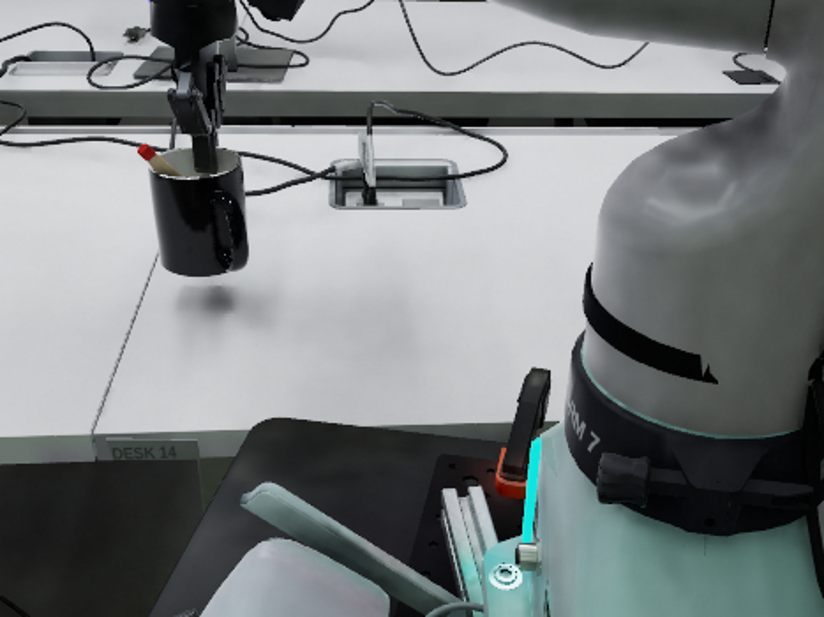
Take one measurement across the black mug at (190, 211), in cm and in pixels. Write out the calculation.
Real size ≈ 8.2 cm
Opposite edges: (153, 215), (246, 207)
Size in pixels = √((246 − 153)² + (215 − 207)²) = 93 px
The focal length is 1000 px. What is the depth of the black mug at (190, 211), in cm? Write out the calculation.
Depth = focal length × real size ÷ size in pixels = 1000 × 8.2 ÷ 93 = 88.2 cm
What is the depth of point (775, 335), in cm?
37.4
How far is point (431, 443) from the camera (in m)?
0.711
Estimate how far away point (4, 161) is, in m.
1.245
